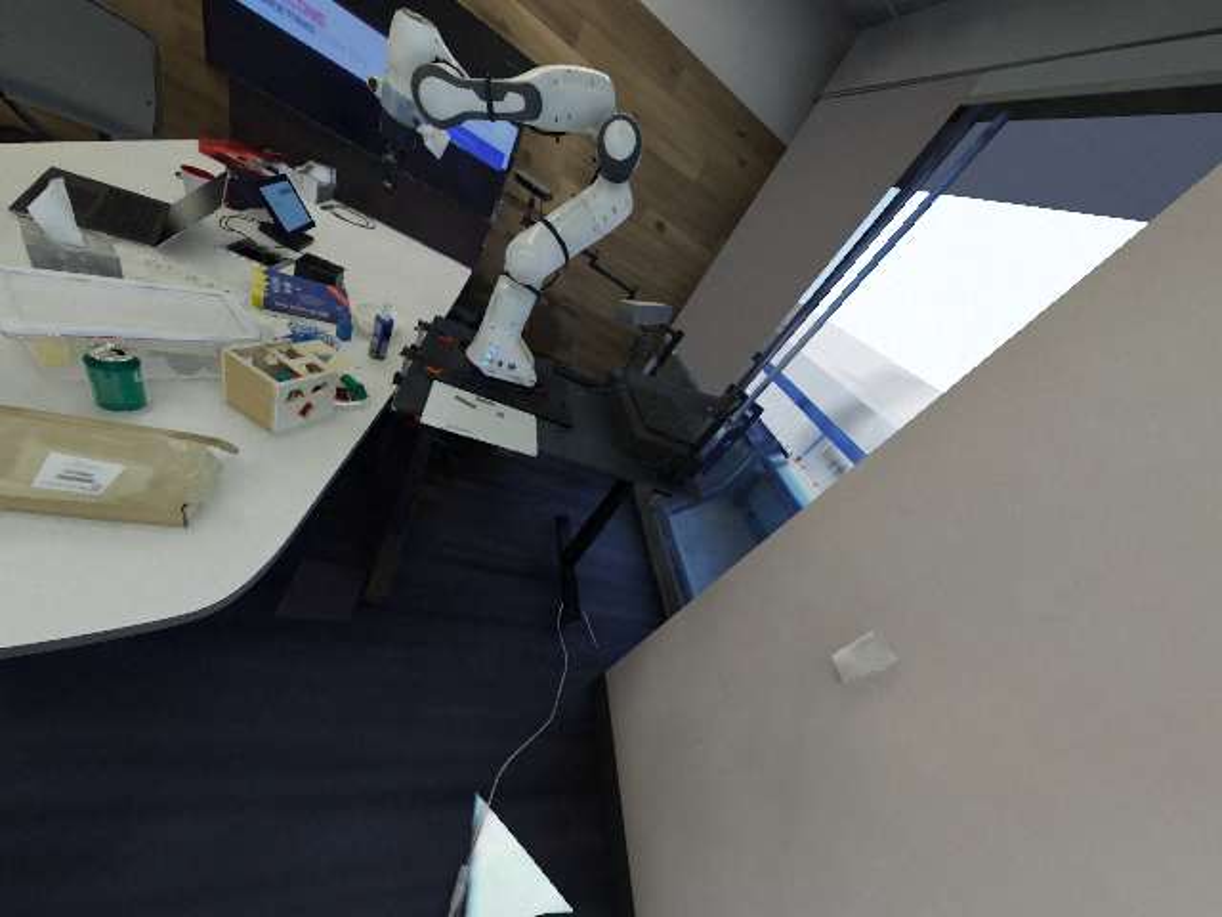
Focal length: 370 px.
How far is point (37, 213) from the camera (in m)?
0.713
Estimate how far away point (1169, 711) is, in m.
0.462
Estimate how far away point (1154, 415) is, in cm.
53.9
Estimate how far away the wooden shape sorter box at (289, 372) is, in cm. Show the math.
Real size ≈ 21.3 cm
Endpoints: (284, 338), (297, 427)
Apparent size = √((297 - 284)² + (427 - 338)²) = 90 px
Depth = focal length × real size / apparent size = 370 × 21.3 / 90 = 87.6 cm
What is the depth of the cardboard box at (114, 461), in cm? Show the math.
Real size ≈ 15.8 cm
Endpoints: (106, 521), (120, 422)
Apparent size = √((120 - 106)² + (521 - 422)²) = 100 px
Depth = focal length × real size / apparent size = 370 × 15.8 / 100 = 58.5 cm
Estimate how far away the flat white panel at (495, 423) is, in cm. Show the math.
Real size ≈ 29.3 cm
Endpoints: (428, 401), (536, 437)
Apparent size = √((536 - 428)² + (437 - 401)²) = 114 px
Depth = focal length × real size / apparent size = 370 × 29.3 / 114 = 95.1 cm
